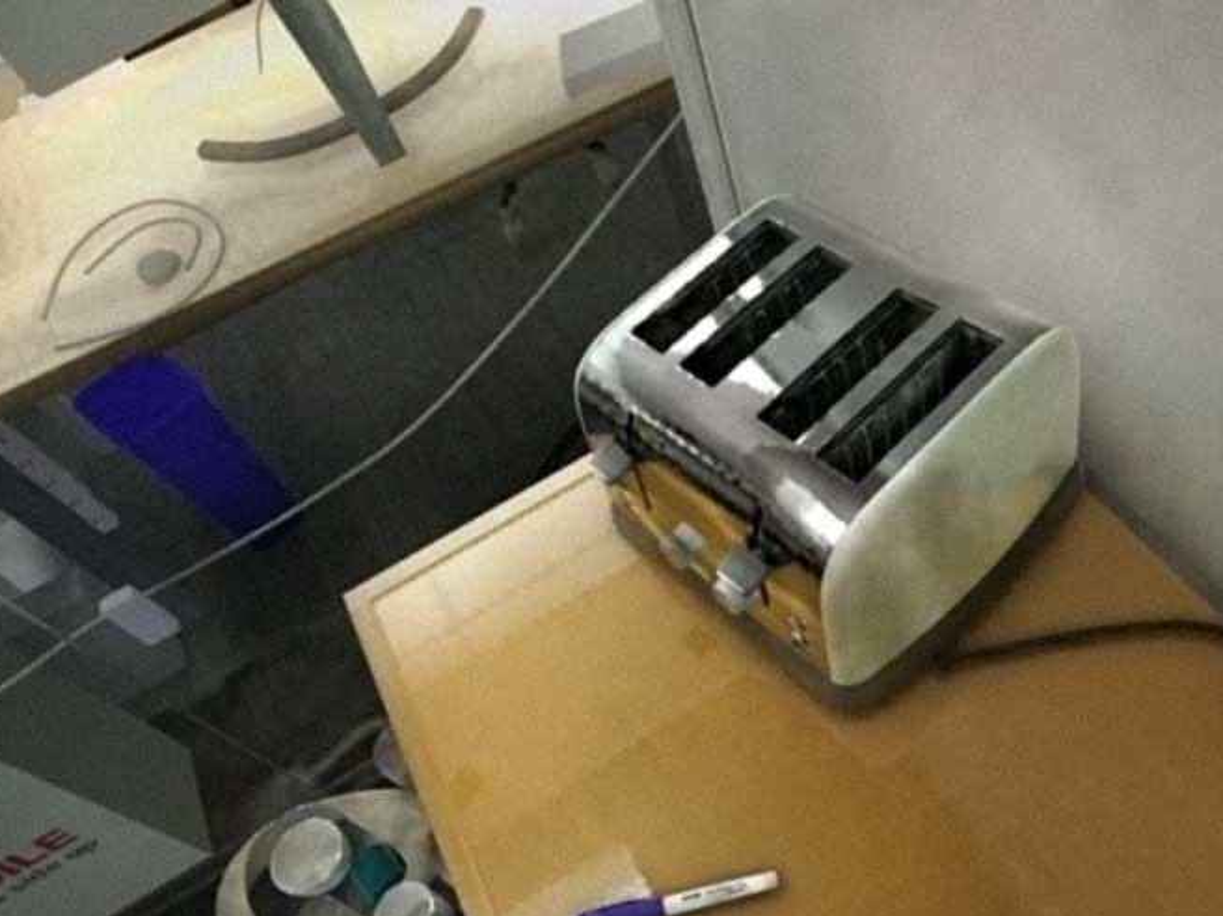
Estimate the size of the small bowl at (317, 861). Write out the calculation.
True size: about 12.3 cm
Edges: (272, 857), (349, 857)
Size in the image = 349 - 272 = 77 px
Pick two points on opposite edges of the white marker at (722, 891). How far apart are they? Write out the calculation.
True size: about 7.3 cm
Edges: (664, 906), (777, 878)
Size in the image = sqrt((777 - 664)^2 + (906 - 878)^2) = 116 px
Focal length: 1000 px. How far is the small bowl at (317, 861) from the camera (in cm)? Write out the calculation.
Depth = focal length * true size / size in the image = 1000 * 12.3 / 77 = 159.7 cm
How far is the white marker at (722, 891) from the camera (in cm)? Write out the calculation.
Depth = focal length * true size / size in the image = 1000 * 7.3 / 116 = 62.9 cm
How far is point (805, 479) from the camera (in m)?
0.587
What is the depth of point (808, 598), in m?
0.605
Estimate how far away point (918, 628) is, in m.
0.667
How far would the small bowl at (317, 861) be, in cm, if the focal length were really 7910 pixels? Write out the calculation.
Depth = focal length * true size / size in the image = 7910 * 12.3 / 77 = 1263.5 cm
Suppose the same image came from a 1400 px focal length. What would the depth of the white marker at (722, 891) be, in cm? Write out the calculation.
Depth = focal length * true size / size in the image = 1400 * 7.3 / 116 = 88.1 cm
